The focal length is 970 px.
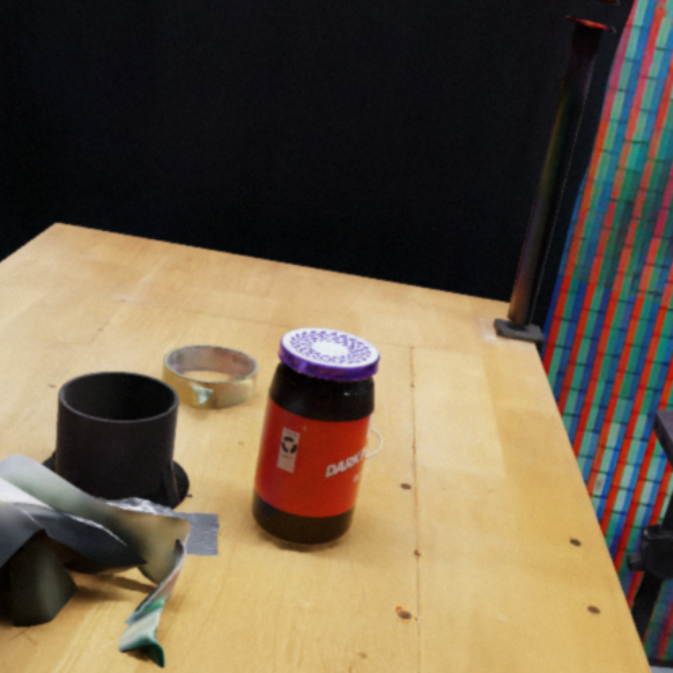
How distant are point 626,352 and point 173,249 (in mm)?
742

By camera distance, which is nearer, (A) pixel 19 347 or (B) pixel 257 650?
(B) pixel 257 650

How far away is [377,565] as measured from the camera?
2.094ft

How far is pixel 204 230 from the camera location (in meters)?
1.285

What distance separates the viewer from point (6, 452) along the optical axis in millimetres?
698

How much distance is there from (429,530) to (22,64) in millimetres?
829

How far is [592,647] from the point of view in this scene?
0.592 meters

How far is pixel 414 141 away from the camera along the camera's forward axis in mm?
1284

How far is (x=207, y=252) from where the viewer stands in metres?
1.218

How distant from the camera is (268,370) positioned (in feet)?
2.968

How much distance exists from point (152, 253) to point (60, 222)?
15.0cm

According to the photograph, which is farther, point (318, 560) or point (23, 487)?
point (318, 560)

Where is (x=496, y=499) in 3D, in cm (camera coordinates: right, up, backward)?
(12.4, -12.6, -74.6)

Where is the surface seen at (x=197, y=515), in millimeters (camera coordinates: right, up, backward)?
(-93, -121, -660)

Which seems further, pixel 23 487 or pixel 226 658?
pixel 23 487

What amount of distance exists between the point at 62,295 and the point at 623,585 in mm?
1116

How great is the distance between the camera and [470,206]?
1.334 meters

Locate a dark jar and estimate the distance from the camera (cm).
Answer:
(296, 420), 61.0 cm
